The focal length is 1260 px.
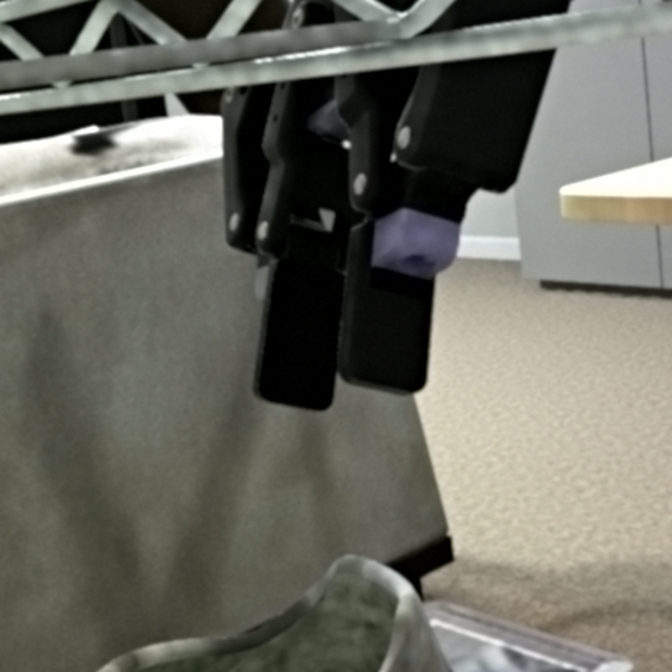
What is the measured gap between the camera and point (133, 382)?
1494 millimetres

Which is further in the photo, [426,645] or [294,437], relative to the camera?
[294,437]

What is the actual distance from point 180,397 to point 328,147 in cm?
122.1

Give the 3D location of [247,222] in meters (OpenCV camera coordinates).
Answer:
(-0.025, -0.031, 0.351)

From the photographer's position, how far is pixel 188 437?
1.554 meters

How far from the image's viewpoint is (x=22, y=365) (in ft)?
4.594

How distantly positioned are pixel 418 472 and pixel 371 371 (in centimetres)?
156.3

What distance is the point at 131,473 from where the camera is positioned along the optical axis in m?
1.504

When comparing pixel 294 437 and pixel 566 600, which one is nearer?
pixel 294 437

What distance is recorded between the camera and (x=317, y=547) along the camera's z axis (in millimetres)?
1721

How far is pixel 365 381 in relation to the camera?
0.949ft

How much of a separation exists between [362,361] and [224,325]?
129.1cm

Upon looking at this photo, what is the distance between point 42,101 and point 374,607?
17.0 cm

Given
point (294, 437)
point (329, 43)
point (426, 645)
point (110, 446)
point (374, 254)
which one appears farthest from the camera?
point (294, 437)

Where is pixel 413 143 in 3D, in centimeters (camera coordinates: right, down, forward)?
(1.7, -4.2, 27.7)

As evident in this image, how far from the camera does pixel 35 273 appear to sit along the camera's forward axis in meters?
1.400

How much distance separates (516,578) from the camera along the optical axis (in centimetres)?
202.1

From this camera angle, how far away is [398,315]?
295 mm

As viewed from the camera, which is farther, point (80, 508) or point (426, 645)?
point (80, 508)

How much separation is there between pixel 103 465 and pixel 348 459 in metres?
0.391

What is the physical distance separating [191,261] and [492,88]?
1.271 meters

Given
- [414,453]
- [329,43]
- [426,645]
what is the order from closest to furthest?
[329,43] → [426,645] → [414,453]

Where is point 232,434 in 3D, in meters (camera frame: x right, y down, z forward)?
(-0.131, 0.125, 1.600)
